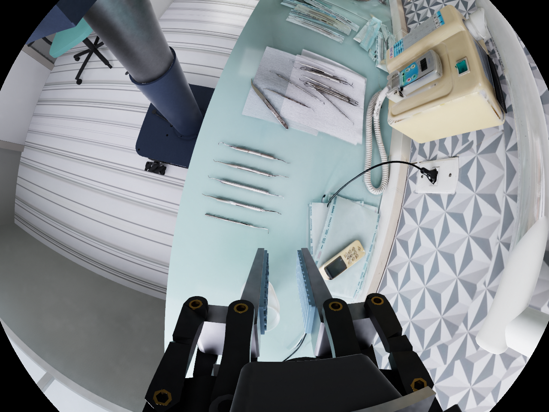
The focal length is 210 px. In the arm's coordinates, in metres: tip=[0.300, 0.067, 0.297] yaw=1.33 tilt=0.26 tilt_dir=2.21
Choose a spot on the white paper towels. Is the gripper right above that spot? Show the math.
White paper towels: at (335, 125)
Spot straight below the gripper: (253, 216)
Offset right in the image: about 0.206 m
Offset up in the image: about 0.226 m
Image right, in the arm's axes = (cos(yaw), sin(yaw)) = (cos(1.33), sin(1.33)) = (0.238, 0.971)
Image up, in the arm's axes = (-sin(yaw), cos(yaw)) = (-0.971, 0.238)
Move = offset right * image right + offset up * image up = 0.206 * (0.238, 0.971) + 0.226 * (-0.971, 0.238) = (-0.170, 0.254) m
New position = tip + move = (0.300, 0.067) + (-0.170, 0.254) = (0.130, 0.321) m
Distance to move = sqrt((-0.170)^2 + 0.254^2) = 0.306 m
Lined up (within 0.02 m)? 0.306 >= 0.02, so no
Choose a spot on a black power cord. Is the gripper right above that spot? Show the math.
Black power cord: at (432, 175)
Spot straight below the gripper: (253, 216)
Offset right in the image: about 0.380 m
Offset up in the image: about 0.095 m
Image right, in the arm's axes = (cos(yaw), sin(yaw)) = (cos(1.33), sin(1.33)) = (0.238, 0.971)
Image up, in the arm's axes = (-sin(yaw), cos(yaw)) = (-0.971, 0.238)
Move = offset right * image right + offset up * image up = 0.380 * (0.238, 0.971) + 0.095 * (-0.971, 0.238) = (-0.002, 0.392) m
New position = tip + move = (0.300, 0.067) + (-0.002, 0.392) = (0.298, 0.459) m
Distance to move = sqrt((-0.002)^2 + 0.392^2) = 0.392 m
Lined up (within 0.02 m)? 0.392 >= 0.02, so no
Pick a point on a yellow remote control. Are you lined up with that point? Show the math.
Yellow remote control: at (348, 255)
Spot straight below the gripper: (253, 216)
Offset right in the image: about 0.212 m
Offset up in the image: about -0.091 m
Image right, in the arm's axes = (cos(yaw), sin(yaw)) = (cos(1.33), sin(1.33)) = (0.238, 0.971)
Image up, in the arm's axes = (-sin(yaw), cos(yaw)) = (-0.971, 0.238)
Move = offset right * image right + offset up * image up = 0.212 * (0.238, 0.971) + (-0.091) * (-0.971, 0.238) = (0.139, 0.184) m
New position = tip + move = (0.300, 0.067) + (0.139, 0.184) = (0.439, 0.251) m
Distance to move = sqrt(0.139^2 + 0.184^2) = 0.231 m
Lined up (within 0.02 m)? 0.231 >= 0.02, so no
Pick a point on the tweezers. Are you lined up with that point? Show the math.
Tweezers: at (267, 104)
Spot straight below the gripper: (253, 216)
Offset right in the image: about 0.032 m
Offset up in the image: about 0.264 m
Image right, in the arm's axes = (cos(yaw), sin(yaw)) = (cos(1.33), sin(1.33)) = (0.238, 0.971)
Image up, in the arm's axes = (-sin(yaw), cos(yaw)) = (-0.971, 0.238)
Move = offset right * image right + offset up * image up = 0.032 * (0.238, 0.971) + 0.264 * (-0.971, 0.238) = (-0.249, 0.094) m
New position = tip + move = (0.300, 0.067) + (-0.249, 0.094) = (0.051, 0.161) m
Distance to move = sqrt((-0.249)^2 + 0.094^2) = 0.266 m
Lined up (within 0.02 m)? 0.266 >= 0.02, so no
